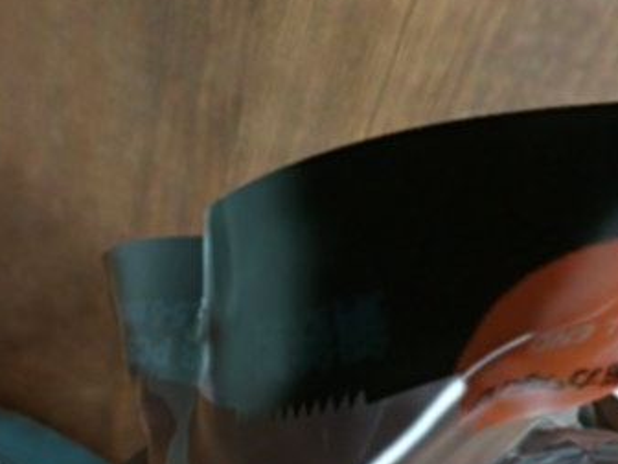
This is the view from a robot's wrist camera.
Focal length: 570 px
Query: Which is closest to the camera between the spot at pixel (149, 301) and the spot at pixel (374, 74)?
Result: The spot at pixel (149, 301), it seems.
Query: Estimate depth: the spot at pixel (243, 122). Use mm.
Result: Somewhere near 287 mm.
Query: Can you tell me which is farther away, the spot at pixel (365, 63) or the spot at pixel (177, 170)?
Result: The spot at pixel (177, 170) is further.
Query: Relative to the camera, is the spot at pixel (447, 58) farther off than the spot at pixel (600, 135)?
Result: Yes
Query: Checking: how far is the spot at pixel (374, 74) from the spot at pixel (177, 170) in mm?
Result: Just about 112 mm.
